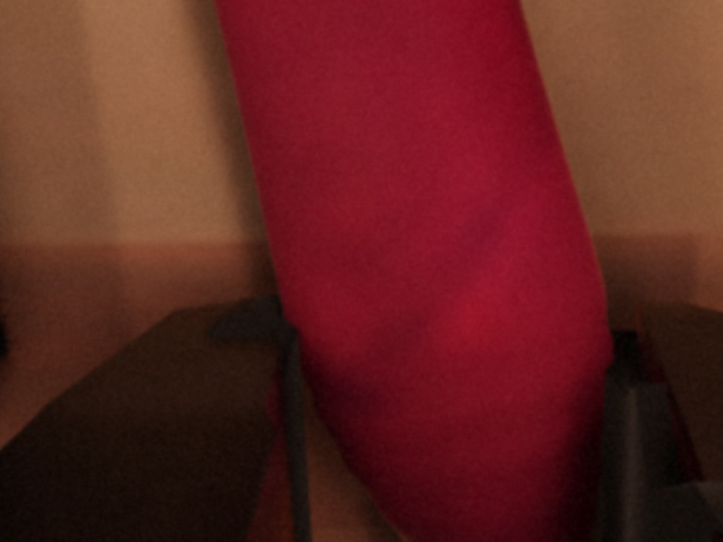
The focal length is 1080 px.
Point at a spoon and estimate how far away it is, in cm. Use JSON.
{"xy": [430, 88], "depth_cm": 6.8}
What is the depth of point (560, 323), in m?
0.077
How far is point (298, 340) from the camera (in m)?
0.079
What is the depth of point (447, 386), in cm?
7.6
